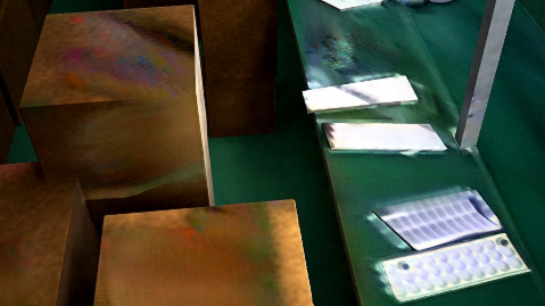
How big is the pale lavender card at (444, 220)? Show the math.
Actual span ≈ 22.6 cm
Endpoints: (392, 230), (492, 211)
Span in the image = √((492 - 392)² + (230 - 211)²) = 102 px
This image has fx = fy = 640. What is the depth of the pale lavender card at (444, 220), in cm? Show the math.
Depth = focal length × actual span / span in the image = 640 × 22.6 / 102 = 141.8 cm
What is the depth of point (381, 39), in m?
1.897
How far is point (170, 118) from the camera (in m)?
1.581
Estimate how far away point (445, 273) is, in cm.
126.9
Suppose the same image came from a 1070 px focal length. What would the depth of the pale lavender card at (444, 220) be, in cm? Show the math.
Depth = focal length × actual span / span in the image = 1070 × 22.6 / 102 = 237.1 cm
